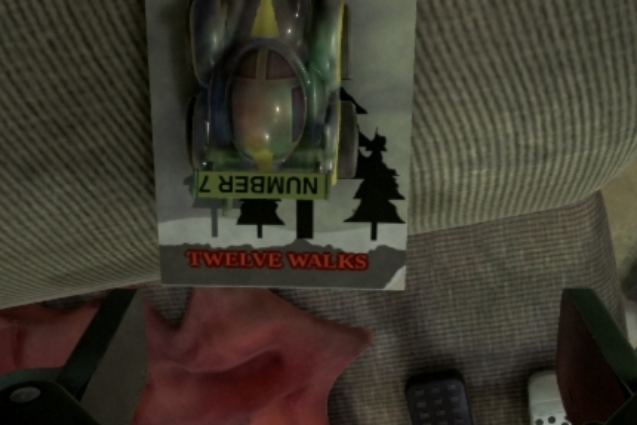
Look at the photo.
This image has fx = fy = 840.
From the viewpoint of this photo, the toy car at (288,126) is 0.290 m away.
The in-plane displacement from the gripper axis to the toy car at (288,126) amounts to 0.021 m to the left and 0.014 m up.
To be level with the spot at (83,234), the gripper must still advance 0.208 m.
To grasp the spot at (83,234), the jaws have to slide left.
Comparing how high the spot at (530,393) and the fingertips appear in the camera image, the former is lower.
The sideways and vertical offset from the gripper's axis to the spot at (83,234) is 0.126 m to the left and 0.062 m down.
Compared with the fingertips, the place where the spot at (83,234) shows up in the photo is higher.
